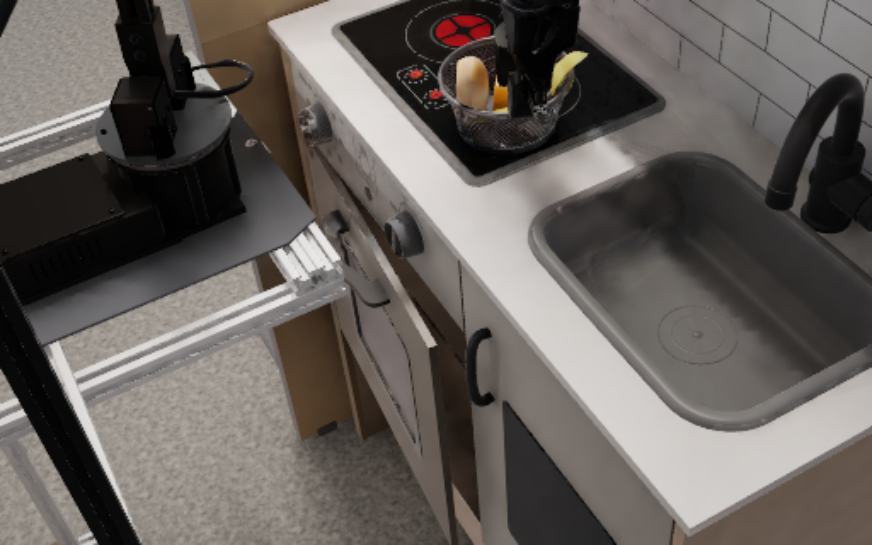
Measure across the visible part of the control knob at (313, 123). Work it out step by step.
Real size: about 3.6 cm
Edge pixels: (306, 108), (323, 142)
Size in pixels = sqrt((323 - 306)^2 + (142 - 108)^2) = 38 px
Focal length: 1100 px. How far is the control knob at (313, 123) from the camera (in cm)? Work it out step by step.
Depth = focal length * real size / size in pixels = 1100 * 3.6 / 38 = 104.2 cm
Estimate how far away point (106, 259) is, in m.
0.82
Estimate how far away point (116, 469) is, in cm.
154.1
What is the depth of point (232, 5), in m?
1.04
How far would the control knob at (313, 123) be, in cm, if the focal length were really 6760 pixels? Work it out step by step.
Depth = focal length * real size / size in pixels = 6760 * 3.6 / 38 = 640.4 cm
